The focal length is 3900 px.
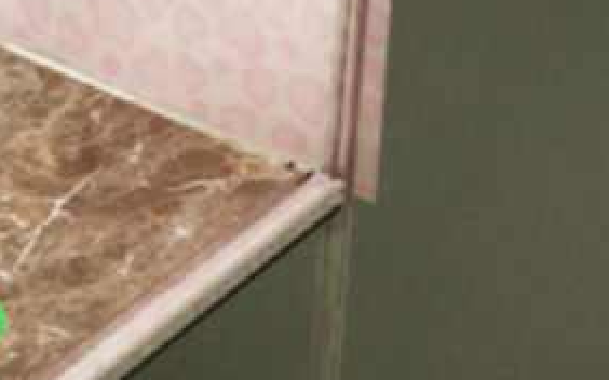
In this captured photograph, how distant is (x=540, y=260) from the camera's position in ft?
20.158

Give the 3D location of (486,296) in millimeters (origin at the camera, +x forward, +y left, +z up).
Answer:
(6051, -283, -166)

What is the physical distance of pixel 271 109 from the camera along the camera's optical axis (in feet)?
16.459

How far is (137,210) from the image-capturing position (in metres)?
4.830

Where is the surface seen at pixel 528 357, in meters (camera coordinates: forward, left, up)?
(5.923, -0.340, -0.254)

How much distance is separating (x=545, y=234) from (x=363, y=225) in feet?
0.949

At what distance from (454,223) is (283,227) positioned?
4.615 feet

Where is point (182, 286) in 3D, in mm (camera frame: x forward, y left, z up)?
(4717, 148, -116)

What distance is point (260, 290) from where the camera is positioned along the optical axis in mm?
6030

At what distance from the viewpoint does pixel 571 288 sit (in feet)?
19.961

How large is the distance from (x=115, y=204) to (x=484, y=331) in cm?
125.9

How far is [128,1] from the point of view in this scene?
5.081 metres

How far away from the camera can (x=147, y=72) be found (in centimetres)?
511.6

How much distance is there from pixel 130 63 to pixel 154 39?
0.204 feet

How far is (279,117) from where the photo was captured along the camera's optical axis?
501.5 cm

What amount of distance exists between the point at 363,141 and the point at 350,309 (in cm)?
108.3

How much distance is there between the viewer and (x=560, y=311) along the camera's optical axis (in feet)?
19.779
